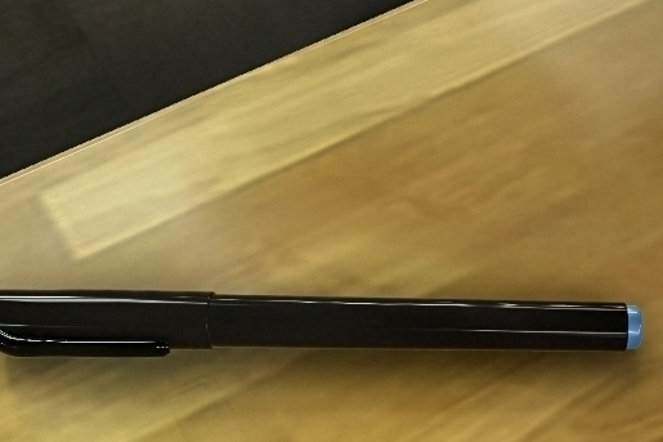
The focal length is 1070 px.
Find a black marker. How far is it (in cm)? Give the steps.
Pixel: (424, 316)
Edges: (208, 320), (642, 326)
Size in pixels = sqrt((642 - 208)^2 + (326 - 320)^2) = 434 px
Real size: about 8.8 cm
Distance from the camera = focal length * real size / size in pixels = 1070 * 8.8 / 434 = 21.7 cm
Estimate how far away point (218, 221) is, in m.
0.261
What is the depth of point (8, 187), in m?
0.279
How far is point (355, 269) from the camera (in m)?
0.245
